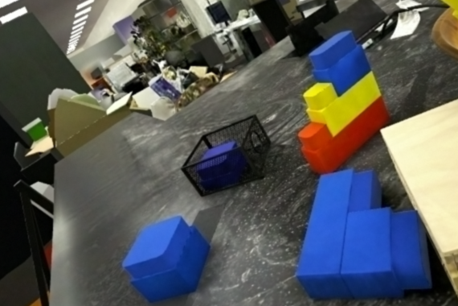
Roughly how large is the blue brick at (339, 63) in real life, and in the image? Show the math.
Physical size: about 7.0 cm
Edges: (316, 81), (362, 47)
Apparent size = sqrt((362 - 316)^2 + (81 - 47)^2) = 57 px
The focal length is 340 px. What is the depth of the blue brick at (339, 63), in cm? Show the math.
Depth = focal length * physical size / apparent size = 340 * 7.0 / 57 = 41.8 cm
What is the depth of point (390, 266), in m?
0.240
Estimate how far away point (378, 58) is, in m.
0.668
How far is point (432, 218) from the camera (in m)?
0.222
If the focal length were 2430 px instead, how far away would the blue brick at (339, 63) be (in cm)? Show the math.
Depth = focal length * physical size / apparent size = 2430 * 7.0 / 57 = 298.4 cm
